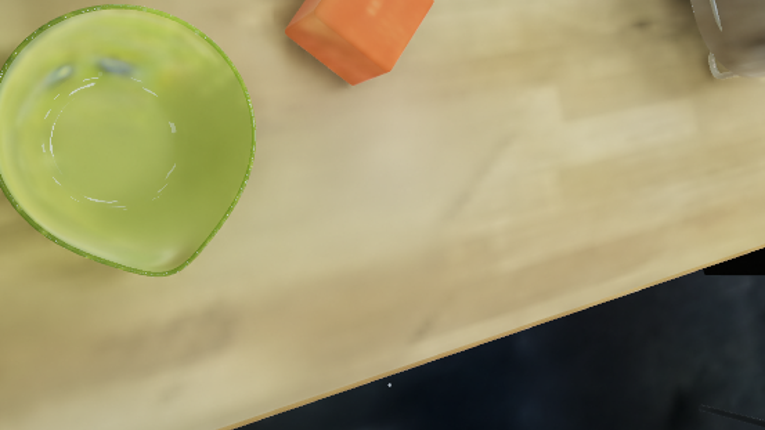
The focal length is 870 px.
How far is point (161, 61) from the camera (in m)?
0.433
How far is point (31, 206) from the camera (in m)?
0.387
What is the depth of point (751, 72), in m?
0.556
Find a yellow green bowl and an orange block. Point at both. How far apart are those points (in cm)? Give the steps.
Yellow green bowl: at (82, 109), depth ≈ 42.9 cm
Orange block: at (334, 21), depth ≈ 44.1 cm
Difference in the image plane ≈ 13.1 cm
Depth difference = 44.1 - 42.9 = 1.2 cm
Distance = sqrt(difference in the image plane^2 + depth difference^2) = sqrt(13.1^2 + 1.2^2) = 13.2 cm
